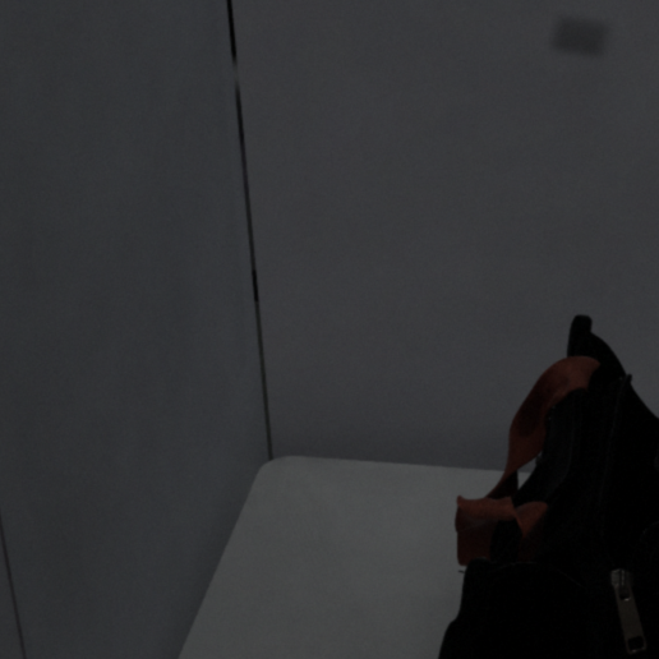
the spot at [492, 526] depth (from camera) - 41.6 inches
distance from camera to the spot at [429, 605] - 47.8 inches
camera depth of the spot at [562, 507] - 39.5 inches
distance from camera to the spot at [563, 363] - 42.1 inches
